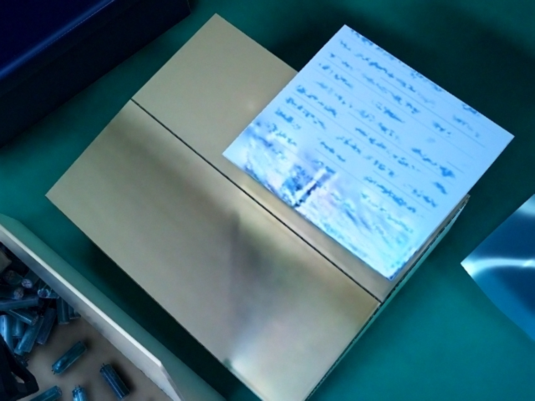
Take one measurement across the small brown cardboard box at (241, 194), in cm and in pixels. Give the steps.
True size: about 33.5 cm
Edges: (129, 100), (381, 311)
Apparent size = sqrt((381 - 129)^2 + (311 - 100)^2) = 329 px
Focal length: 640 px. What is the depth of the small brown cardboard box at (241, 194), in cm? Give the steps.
Depth = focal length * true size / apparent size = 640 * 33.5 / 329 = 65.2 cm
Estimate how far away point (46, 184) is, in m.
0.80
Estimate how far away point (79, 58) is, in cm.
77.3
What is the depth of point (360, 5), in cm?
83.0
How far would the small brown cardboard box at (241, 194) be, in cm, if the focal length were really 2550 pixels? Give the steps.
Depth = focal length * true size / apparent size = 2550 * 33.5 / 329 = 259.7 cm
